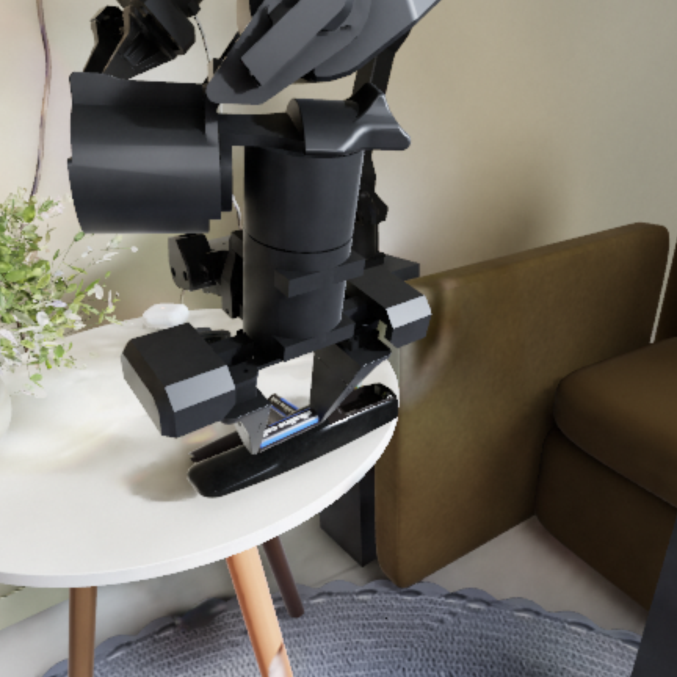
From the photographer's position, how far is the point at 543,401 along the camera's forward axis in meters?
1.030

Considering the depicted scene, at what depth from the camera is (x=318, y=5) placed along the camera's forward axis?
0.208 metres

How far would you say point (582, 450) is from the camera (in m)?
0.996

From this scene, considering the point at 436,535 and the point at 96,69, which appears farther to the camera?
the point at 436,535

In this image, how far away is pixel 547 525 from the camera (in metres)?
1.097

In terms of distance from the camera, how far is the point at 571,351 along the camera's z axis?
102.5cm

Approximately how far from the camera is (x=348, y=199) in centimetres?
26.3

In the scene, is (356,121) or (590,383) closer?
(356,121)

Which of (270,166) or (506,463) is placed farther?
(506,463)

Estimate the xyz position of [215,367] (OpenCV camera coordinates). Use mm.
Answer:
(-62, 15, 277)

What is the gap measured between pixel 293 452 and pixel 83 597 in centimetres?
38.0

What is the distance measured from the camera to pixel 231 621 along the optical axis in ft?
3.125

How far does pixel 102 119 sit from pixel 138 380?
0.397 ft

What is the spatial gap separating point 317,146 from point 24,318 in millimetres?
282

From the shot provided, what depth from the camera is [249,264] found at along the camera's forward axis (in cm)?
28.3

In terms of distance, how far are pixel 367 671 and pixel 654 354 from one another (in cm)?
76.3

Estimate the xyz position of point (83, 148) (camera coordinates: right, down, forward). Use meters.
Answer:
(-0.102, -0.076, 0.220)
